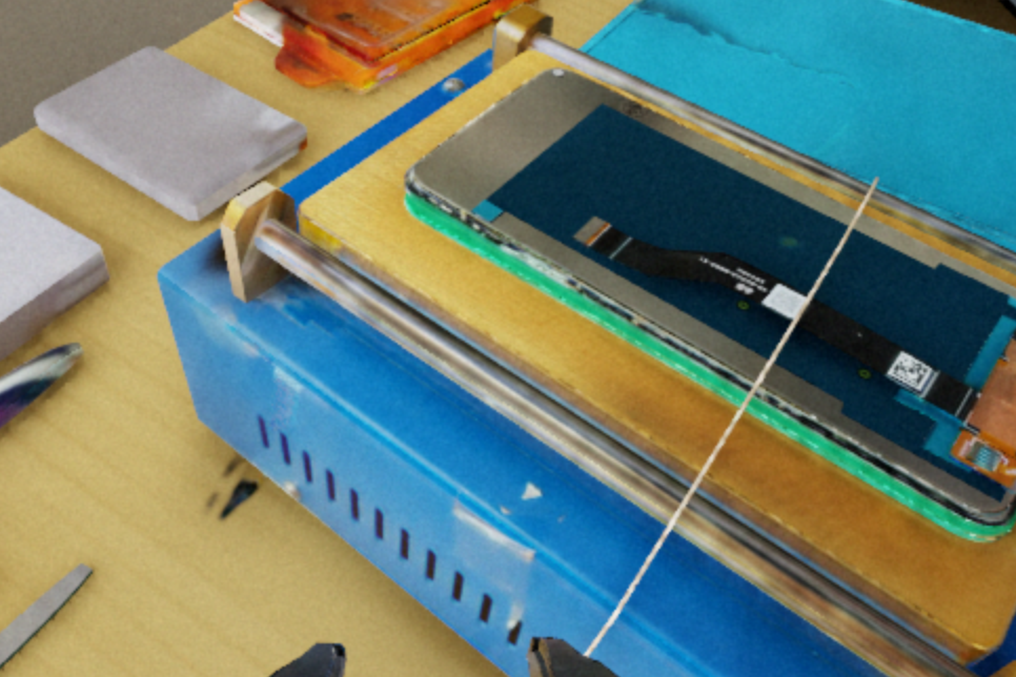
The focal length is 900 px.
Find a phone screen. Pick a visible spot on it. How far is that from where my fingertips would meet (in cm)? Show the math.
Where the fingertips would meet: at (434, 650), depth: about 11.6 cm
Phone screen: at (636, 192), depth: about 24.2 cm
Forward = object depth - fingertip depth = 24.2 - 11.6 = 12.6 cm
Right of the fingertips: about 5.6 cm
Down from the fingertips: about -8.5 cm
Total distance = sqrt(forward^2 + right^2 + down^2) = sqrt(12.6^2 + 5.6^2 + (-8.5)^2) = 16.2 cm
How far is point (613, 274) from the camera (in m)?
0.223
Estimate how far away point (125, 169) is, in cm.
40.4
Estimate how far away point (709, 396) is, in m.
0.208
